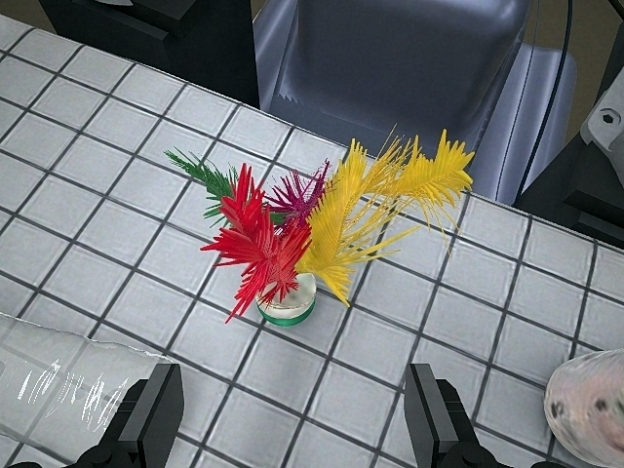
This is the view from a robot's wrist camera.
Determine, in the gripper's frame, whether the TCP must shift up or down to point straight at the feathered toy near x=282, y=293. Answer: down
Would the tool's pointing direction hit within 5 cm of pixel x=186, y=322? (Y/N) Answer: N
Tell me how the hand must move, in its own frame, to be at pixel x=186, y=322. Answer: left: 7.4 cm, down: 5.5 cm, forward: 13.1 cm
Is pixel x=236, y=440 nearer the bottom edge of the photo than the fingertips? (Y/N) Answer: Y
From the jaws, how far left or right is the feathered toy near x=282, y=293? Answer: left: 1.0 cm
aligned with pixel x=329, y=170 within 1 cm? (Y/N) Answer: N
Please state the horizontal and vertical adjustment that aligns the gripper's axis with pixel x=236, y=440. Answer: left: 3.8 cm, down: 10.6 cm
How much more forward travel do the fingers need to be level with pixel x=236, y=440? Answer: 8.4 cm
